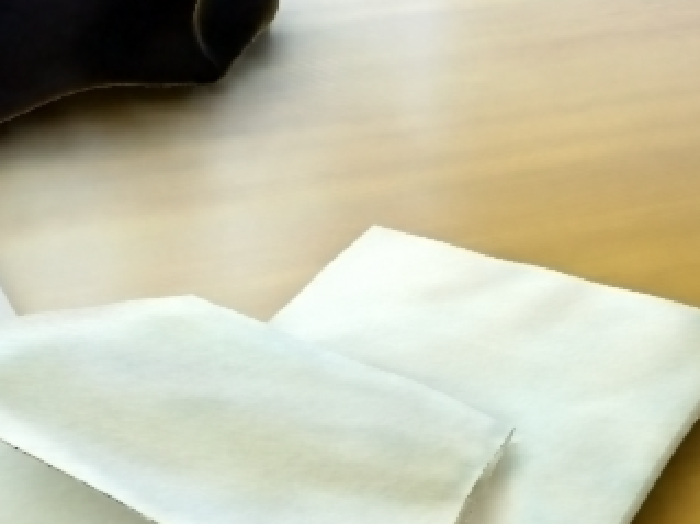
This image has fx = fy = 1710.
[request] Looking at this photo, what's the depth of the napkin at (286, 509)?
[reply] Somewhere near 343 millimeters.
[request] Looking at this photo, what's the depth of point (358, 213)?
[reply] Somewhere near 525 millimeters.
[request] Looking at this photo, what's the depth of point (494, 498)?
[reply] Somewhere near 385 millimeters.
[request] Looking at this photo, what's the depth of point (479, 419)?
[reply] Somewhere near 402 millimeters.
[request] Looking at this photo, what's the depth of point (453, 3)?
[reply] Somewhere near 679 millimeters.
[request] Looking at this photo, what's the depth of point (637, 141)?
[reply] Somewhere near 571 millimeters.
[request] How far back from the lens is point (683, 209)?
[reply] Looks like 530 millimeters.
